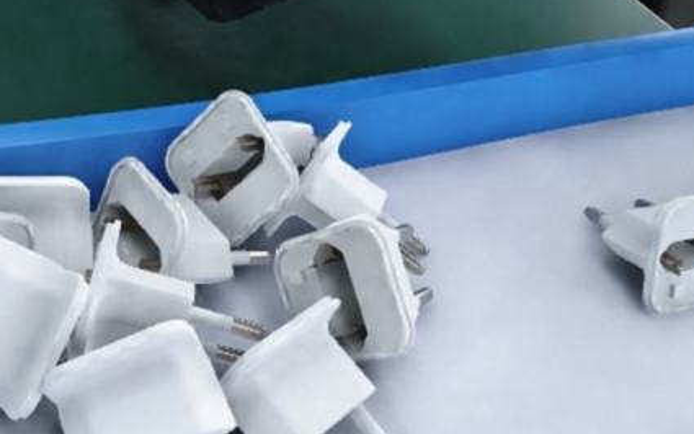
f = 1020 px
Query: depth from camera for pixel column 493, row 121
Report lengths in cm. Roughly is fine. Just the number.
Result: 33
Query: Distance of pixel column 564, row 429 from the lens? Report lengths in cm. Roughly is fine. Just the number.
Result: 25
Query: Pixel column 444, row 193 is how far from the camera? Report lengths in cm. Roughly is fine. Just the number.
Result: 31
